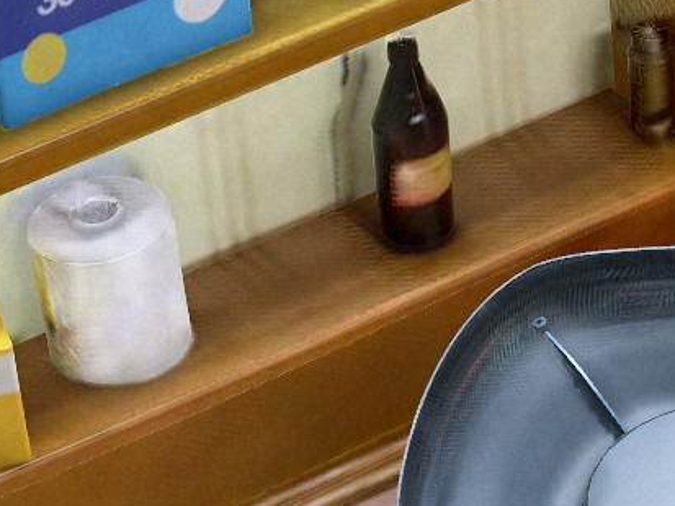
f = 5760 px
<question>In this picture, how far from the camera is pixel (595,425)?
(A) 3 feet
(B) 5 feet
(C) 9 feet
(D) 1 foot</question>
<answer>C</answer>
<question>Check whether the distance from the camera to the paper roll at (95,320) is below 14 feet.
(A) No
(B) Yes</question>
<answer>B</answer>
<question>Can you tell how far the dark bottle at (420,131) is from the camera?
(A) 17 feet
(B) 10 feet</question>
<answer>B</answer>
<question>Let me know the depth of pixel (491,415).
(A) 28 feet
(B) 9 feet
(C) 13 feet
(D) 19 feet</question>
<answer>B</answer>
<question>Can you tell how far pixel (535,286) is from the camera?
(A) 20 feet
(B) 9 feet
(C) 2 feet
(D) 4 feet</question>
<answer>B</answer>
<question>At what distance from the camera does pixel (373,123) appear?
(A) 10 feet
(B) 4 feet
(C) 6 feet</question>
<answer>A</answer>
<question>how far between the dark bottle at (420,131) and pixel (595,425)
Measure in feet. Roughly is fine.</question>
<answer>1 foot</answer>
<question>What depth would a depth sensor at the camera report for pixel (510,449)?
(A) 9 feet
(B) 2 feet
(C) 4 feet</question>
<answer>A</answer>
